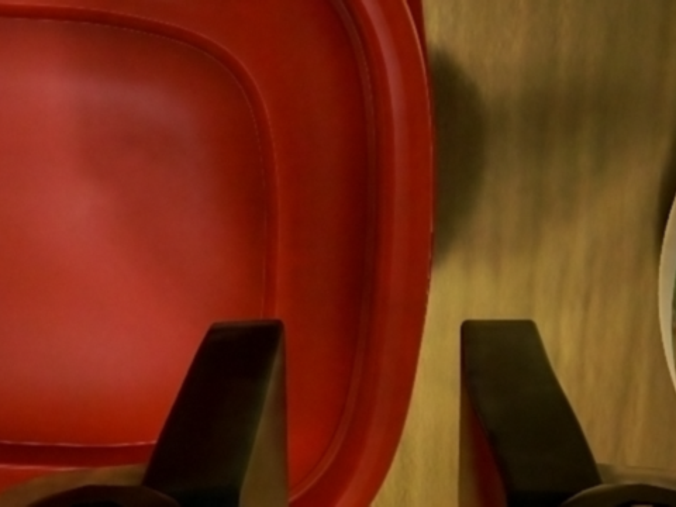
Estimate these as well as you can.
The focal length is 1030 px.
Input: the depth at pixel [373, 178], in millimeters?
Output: 149
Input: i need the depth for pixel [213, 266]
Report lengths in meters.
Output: 0.152
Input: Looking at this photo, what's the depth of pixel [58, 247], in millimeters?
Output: 152
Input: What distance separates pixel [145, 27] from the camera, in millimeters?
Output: 141
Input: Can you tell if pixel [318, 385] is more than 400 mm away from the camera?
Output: no
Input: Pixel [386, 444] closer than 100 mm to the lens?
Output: no
